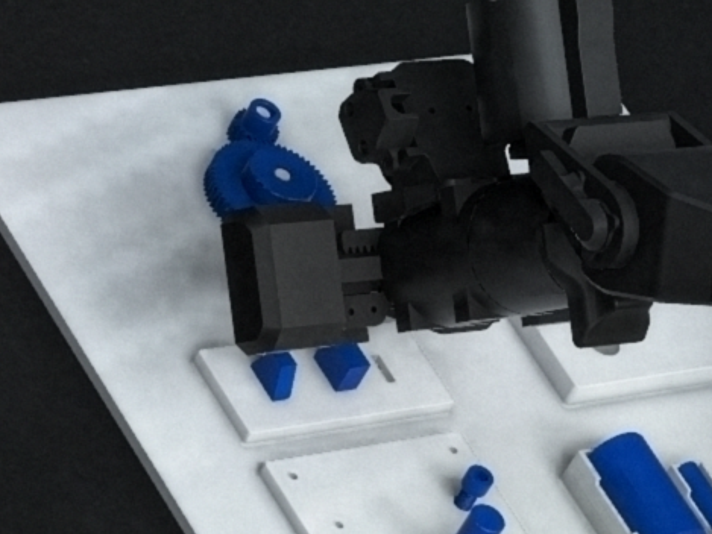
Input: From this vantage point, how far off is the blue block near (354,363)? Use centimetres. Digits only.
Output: 234
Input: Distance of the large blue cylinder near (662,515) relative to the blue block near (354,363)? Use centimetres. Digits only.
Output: 15
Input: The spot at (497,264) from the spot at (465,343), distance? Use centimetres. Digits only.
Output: 24
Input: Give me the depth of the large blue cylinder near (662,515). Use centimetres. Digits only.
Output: 235
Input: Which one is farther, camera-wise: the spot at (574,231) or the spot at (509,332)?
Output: spot at (509,332)
